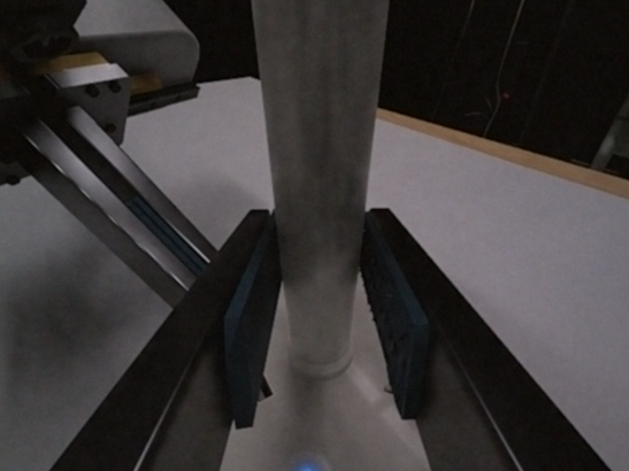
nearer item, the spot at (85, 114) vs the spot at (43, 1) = The spot at (43, 1)
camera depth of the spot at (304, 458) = 8.2 cm
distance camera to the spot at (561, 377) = 13.2 cm
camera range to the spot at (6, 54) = 9.8 cm
